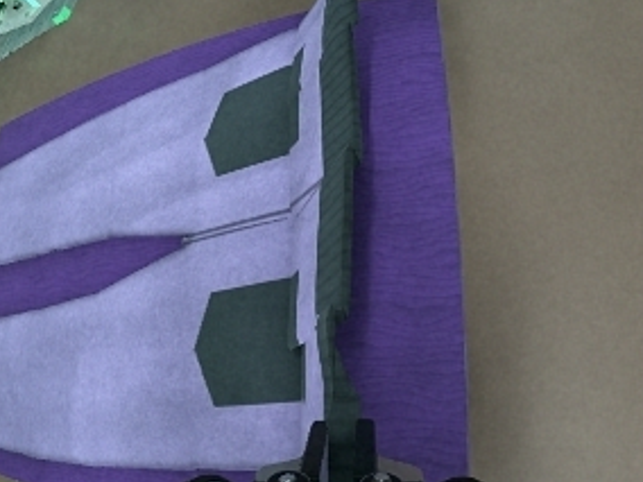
Estimate how far from the lens pixel (406,349) is.
I'd say 23.5 centimeters.

Is the cloth at (229,306) out past 40 centimeters from the camera? (Y/N)
N

If I'm looking through this camera, how far away is pixel (406,268)?
Estimated at 24.9 centimeters.

For my depth test, please say which of pixel (383,467) and pixel (429,107) is the farther object.
Pixel (429,107) is the more distant one.

Pixel (496,442) — depth?
27.4 centimeters, roughly.

Who is nearer to the camera, pixel (533,471) or pixel (132,288)?
Pixel (533,471) is in front.

Between pixel (533,471) and the cloth at (229,306), what's the distance?
It's about 21.5 centimeters.

